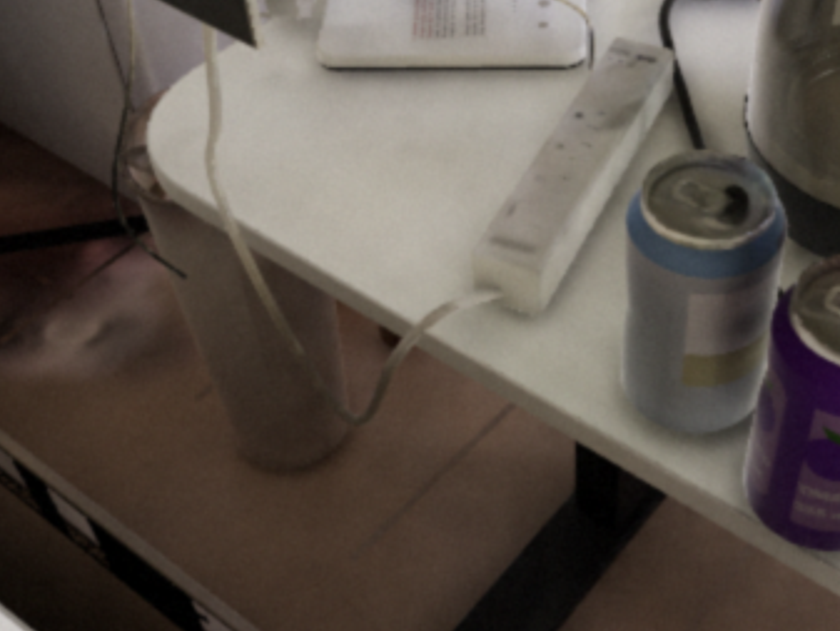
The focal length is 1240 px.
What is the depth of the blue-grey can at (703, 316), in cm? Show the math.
Real span ≈ 12.8 cm
Edge pixels: (699, 433), (709, 150)
Span in the image = √((709 − 699)² + (433 − 150)²) = 283 px
Depth = focal length × real span ÷ span in the image = 1240 × 12.8 ÷ 283 = 56.1 cm
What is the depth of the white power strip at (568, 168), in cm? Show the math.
Real span ≈ 4.5 cm
Edge pixels: (538, 151), (610, 193)
Span in the image = √((610 − 538)² + (193 − 151)²) = 83 px
Depth = focal length × real span ÷ span in the image = 1240 × 4.5 ÷ 83 = 67.2 cm
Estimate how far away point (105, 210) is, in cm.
181.0
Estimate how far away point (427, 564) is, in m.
1.381
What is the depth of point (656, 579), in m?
1.358
